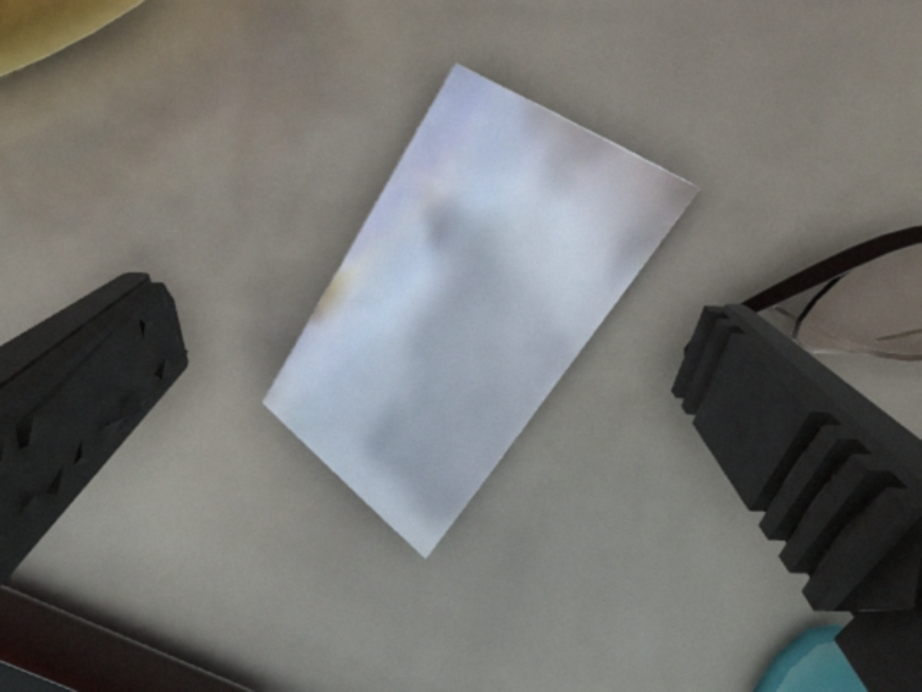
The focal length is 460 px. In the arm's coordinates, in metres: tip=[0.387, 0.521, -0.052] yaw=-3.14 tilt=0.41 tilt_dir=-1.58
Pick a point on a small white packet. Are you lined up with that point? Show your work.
Small white packet: pixel (545, 242)
Going straight down, the gripper lands at: (442, 328)
Offset right in the picture ≈ 0.017 m
Offset up in the picture ≈ 0.016 m
Picture right, in the arm's axes = (cos(yaw), sin(yaw)) = (cos(-3.14), sin(-3.14)) = (-1.000, -0.002)
Picture up, in the arm's axes = (-sin(yaw), cos(yaw)) = (0.002, -1.000)
Move = offset right × picture right + offset up × picture up = 0.017 × (-1.000, -0.002) + 0.016 × (0.002, -1.000) = (-0.017, -0.016) m
Goal = tip + move = (0.387, 0.521) + (-0.017, -0.016) = (0.370, 0.505) m
Length of the move = √((-0.017)² + (-0.016)²) = 0.023 m
Lined up (within 0.02 m)? 0.023 ≥ 0.02, so no
